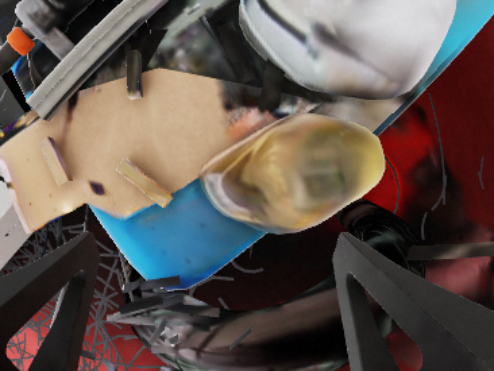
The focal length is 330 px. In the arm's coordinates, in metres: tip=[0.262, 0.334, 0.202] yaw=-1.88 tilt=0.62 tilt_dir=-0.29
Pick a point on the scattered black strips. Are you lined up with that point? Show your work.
Scattered black strips: at (182, 323)
Where the gripper would land, going straight down: (220, 220)
Offset right in the image ≈ -0.035 m
Offset up in the image ≈ -0.106 m
Image right, in the arm's axes = (cos(yaw), sin(yaw)) = (cos(-1.88), sin(-1.88)) = (-0.304, -0.953)
Image up, in the arm's axes = (-sin(yaw), cos(yaw)) = (0.953, -0.304)
Move = offset right × image right + offset up × image up = -0.035 × (-0.304, -0.953) + (-0.106) × (0.953, -0.304) = (-0.090, 0.066) m
Target = tip + move = (0.262, 0.334) + (-0.090, 0.066) = (0.172, 0.400) m
Distance to move = √((-0.090)² + 0.066²) = 0.112 m
Lined up (within 0.02 m)? 0.112 ≥ 0.02, so no
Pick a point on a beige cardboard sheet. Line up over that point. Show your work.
Beige cardboard sheet: at (154, 134)
Where the gripper would land, going straight down: (220, 220)
Offset right in the image ≈ -0.054 m
Offset up in the image ≈ 0.068 m
Image right, in the arm's axes = (cos(yaw), sin(yaw)) = (cos(-1.88), sin(-1.88)) = (-0.304, -0.953)
Image up, in the arm's axes = (-sin(yaw), cos(yaw)) = (0.953, -0.304)
Move = offset right × image right + offset up × image up = -0.054 × (-0.304, -0.953) + 0.068 × (0.953, -0.304) = (0.081, 0.031) m
Target = tip + move = (0.262, 0.334) + (0.081, 0.031) = (0.343, 0.365) m
Distance to move = √(0.081² + 0.031²) = 0.087 m
Lined up before the move (within 0.02 m)? 0.087 ≥ 0.02, so no
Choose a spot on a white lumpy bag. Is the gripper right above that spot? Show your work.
White lumpy bag: at (371, 12)
Where the gripper would land, going straight down: (220, 220)
Offset right in the image ≈ 0.114 m
Offset up in the image ≈ 0.157 m
Image right, in the arm's axes = (cos(yaw), sin(yaw)) = (cos(-1.88), sin(-1.88)) = (-0.304, -0.953)
Image up, in the arm's axes = (-sin(yaw), cos(yaw)) = (0.953, -0.304)
Move = offset right × image right + offset up × image up = 0.114 × (-0.304, -0.953) + 0.157 × (0.953, -0.304) = (0.115, -0.156) m
Target = tip + move = (0.262, 0.334) + (0.115, -0.156) = (0.377, 0.178) m
Distance to move = √(0.115² + (-0.156)²) = 0.194 m
Lined up (within 0.02 m)? 0.194 ≥ 0.02, so no
